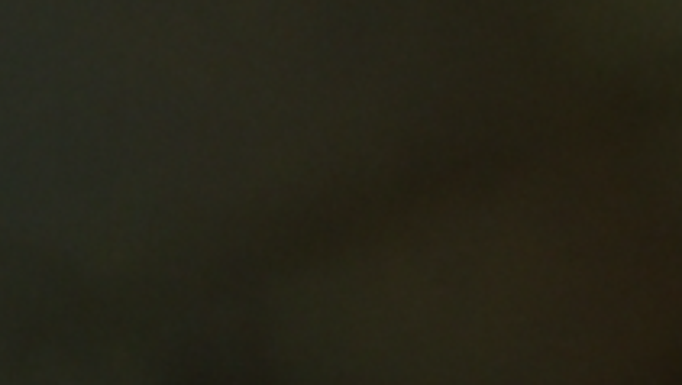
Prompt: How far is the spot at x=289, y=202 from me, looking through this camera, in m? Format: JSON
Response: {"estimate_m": 0.178}

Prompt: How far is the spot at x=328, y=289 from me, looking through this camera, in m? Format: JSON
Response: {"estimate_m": 0.176}

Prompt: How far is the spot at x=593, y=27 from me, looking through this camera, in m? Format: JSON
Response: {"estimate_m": 0.180}

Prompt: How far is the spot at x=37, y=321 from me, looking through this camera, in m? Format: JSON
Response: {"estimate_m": 0.177}

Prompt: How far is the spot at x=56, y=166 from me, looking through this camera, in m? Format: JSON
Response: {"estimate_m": 0.179}

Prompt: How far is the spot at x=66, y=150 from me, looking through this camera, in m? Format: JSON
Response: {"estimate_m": 0.179}

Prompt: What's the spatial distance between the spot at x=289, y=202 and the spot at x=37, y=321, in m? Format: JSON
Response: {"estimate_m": 0.025}

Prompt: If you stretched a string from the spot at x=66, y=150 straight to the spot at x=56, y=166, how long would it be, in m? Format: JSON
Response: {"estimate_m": 0.002}

